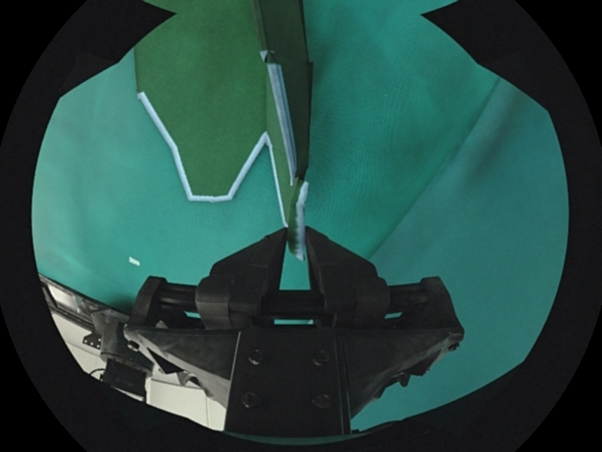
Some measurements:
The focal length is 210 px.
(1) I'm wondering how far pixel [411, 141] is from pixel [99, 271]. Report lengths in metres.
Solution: Estimated: 0.569 m.
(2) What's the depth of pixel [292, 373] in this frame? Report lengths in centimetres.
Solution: Estimated at 4.4 cm.
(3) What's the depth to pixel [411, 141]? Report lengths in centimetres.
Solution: Looks like 26.5 cm.
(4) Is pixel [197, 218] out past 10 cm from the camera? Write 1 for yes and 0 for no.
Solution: 1
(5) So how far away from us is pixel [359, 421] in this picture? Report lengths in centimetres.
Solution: That's 26.5 cm.
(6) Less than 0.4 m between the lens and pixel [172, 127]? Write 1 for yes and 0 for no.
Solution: 1
